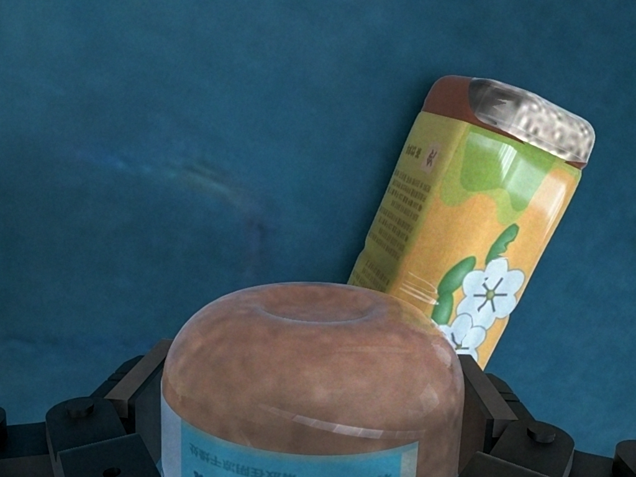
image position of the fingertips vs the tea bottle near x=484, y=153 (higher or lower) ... lower
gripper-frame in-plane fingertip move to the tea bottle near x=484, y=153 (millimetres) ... right: 59, up: 59
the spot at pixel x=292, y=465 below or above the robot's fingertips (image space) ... below
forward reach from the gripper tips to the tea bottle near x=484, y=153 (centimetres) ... 5.6
